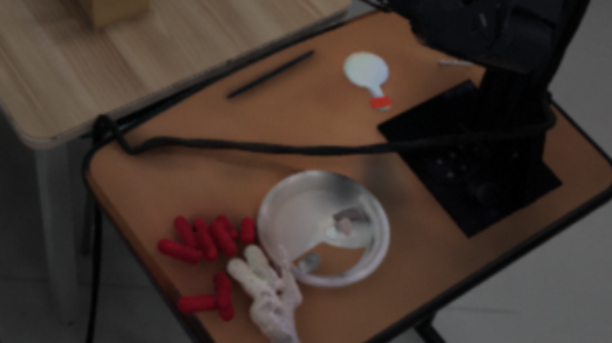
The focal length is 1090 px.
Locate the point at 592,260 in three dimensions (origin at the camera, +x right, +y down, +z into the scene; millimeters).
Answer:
(637, 198, 2449)

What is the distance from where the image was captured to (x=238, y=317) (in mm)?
1431

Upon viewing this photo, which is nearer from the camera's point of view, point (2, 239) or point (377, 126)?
point (377, 126)

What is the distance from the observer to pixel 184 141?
155.5cm

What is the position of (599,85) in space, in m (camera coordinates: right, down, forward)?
(0.736, -0.217, 2.753)

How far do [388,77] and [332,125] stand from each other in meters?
0.138

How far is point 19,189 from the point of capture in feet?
7.723

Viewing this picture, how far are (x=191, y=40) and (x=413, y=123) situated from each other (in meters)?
0.372

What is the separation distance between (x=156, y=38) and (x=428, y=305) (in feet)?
1.962

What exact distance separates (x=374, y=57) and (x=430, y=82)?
97 millimetres

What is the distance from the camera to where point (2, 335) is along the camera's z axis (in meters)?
2.157

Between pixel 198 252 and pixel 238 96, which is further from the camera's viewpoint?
pixel 238 96

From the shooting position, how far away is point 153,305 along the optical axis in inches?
88.18

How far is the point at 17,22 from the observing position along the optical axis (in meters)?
1.676

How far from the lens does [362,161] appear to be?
1.603m

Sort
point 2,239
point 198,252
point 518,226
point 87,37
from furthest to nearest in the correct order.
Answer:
point 2,239 > point 87,37 > point 518,226 > point 198,252

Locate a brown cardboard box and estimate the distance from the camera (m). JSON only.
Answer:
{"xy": [118, 0], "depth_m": 1.659}

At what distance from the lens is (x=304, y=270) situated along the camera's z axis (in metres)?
1.466
